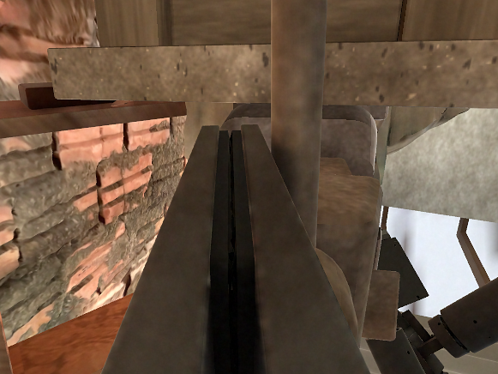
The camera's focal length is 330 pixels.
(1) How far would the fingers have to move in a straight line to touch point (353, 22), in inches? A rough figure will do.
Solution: Around 6 inches.
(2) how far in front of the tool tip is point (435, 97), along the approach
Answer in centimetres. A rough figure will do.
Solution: Around 9 centimetres.
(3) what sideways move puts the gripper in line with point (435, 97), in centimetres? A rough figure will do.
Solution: Right: 10 centimetres.
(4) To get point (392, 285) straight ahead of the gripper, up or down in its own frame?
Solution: Down.
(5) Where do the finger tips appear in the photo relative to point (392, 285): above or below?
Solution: Above.
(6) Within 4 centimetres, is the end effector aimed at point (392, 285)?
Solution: No.
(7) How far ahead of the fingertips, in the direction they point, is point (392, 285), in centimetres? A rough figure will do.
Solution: Around 4 centimetres.
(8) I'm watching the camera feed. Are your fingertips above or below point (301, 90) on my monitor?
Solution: Below.
